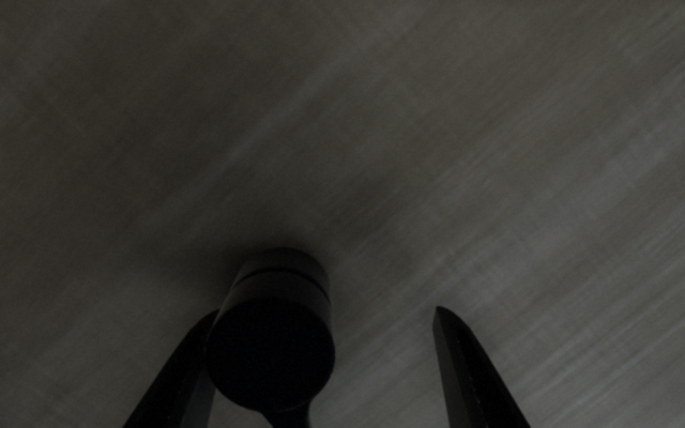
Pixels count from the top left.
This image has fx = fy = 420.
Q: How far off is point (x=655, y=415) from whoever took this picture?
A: 15 cm.
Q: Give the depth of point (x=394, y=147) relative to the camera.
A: 12 cm.
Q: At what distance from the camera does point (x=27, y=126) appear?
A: 11 cm.
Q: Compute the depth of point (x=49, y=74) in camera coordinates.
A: 11 cm.
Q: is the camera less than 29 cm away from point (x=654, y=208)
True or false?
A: True.
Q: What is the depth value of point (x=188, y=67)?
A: 11 cm.
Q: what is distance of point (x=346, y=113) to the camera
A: 12 cm.
